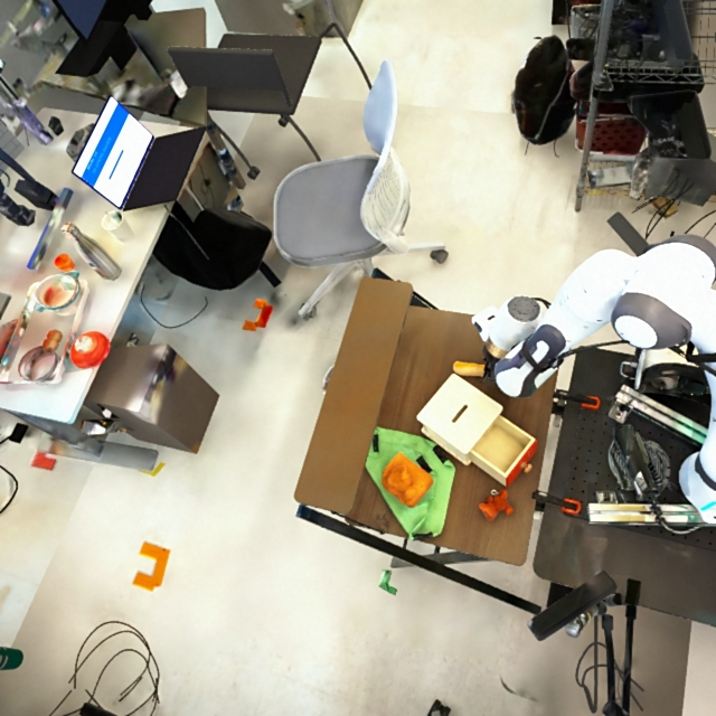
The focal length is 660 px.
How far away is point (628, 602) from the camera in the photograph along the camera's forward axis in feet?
4.712

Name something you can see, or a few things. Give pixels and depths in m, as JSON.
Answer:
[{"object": "light chair", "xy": [341, 199], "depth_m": 2.409}, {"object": "orange plush toy", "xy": [499, 501], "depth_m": 1.569}, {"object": "white wooden box", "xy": [462, 411], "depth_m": 1.708}]

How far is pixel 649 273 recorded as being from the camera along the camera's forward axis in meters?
1.055

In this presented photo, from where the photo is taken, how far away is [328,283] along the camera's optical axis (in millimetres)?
2660

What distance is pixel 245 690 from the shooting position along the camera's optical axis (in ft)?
7.195

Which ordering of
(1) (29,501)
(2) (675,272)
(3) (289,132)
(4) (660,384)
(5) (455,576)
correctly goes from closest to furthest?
(2) (675,272), (4) (660,384), (5) (455,576), (1) (29,501), (3) (289,132)

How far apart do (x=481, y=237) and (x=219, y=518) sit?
1534mm

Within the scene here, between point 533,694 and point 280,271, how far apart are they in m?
1.863

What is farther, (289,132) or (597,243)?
(289,132)

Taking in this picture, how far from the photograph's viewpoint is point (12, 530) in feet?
8.512

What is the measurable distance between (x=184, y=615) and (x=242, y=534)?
13.23 inches

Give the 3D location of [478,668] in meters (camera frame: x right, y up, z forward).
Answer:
(0.379, -0.979, 2.096)

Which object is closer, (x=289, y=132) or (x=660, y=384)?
(x=660, y=384)

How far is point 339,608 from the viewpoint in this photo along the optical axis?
2.249 m

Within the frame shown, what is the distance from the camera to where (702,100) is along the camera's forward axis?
2.863 metres

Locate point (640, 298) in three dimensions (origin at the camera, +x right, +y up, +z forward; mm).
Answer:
(438, 93, 1029)

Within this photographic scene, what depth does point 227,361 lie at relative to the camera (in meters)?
2.741

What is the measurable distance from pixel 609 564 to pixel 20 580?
2128 millimetres
